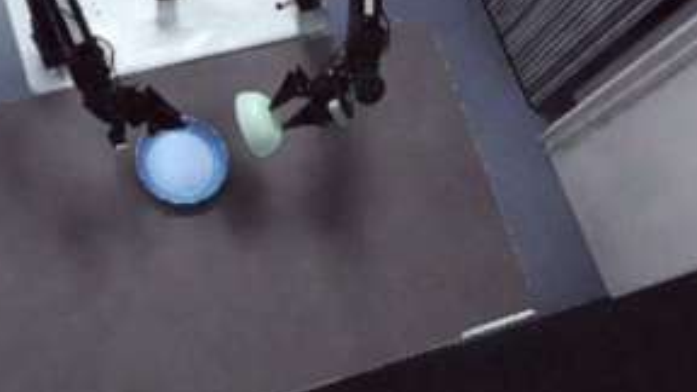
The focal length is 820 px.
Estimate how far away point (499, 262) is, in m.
1.81
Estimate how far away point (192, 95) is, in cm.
181.5
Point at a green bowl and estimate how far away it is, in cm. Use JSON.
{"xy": [250, 105], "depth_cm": 158.6}
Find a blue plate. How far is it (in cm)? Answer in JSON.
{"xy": [163, 173], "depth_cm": 174.6}
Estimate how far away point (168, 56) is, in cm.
183.2
